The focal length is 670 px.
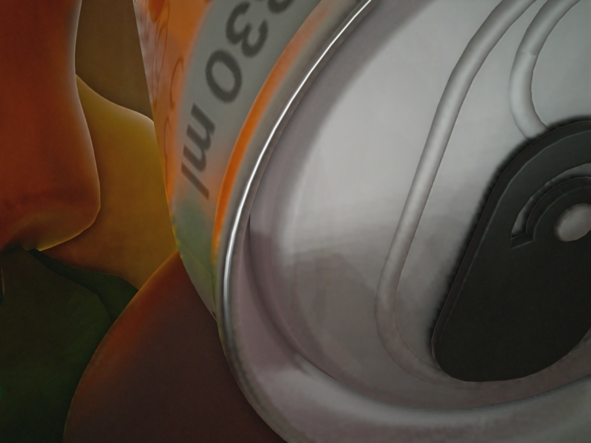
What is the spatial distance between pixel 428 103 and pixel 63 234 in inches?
4.01

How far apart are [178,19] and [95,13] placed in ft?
0.470

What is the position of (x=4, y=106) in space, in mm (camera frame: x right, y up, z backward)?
(-48, 19, -111)

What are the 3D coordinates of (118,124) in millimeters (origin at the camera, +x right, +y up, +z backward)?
(-41, 22, -154)

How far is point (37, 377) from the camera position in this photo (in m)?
0.106

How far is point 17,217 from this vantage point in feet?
0.368

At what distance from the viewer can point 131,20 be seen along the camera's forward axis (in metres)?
0.182

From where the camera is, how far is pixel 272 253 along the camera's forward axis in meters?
0.045

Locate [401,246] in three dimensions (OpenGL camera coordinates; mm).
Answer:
(7, -2, -47)

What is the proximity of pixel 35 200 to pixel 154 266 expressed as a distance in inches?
1.74

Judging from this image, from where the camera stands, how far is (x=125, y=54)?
187 mm

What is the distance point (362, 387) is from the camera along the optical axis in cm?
5.6

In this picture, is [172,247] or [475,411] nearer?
[475,411]

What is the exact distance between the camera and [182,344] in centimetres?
8.0

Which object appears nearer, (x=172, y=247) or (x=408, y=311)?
(x=408, y=311)

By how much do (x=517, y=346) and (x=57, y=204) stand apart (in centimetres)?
8.6

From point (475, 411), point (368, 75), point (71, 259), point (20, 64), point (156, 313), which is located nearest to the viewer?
point (368, 75)

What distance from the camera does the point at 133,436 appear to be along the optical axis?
7.8 centimetres

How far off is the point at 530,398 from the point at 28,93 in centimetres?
9.4

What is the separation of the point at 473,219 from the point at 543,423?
0.090ft

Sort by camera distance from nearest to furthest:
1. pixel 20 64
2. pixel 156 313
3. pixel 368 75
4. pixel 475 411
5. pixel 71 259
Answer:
pixel 368 75 < pixel 475 411 < pixel 156 313 < pixel 20 64 < pixel 71 259

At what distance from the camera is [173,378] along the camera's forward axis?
0.078 metres

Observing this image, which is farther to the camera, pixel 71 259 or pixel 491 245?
pixel 71 259
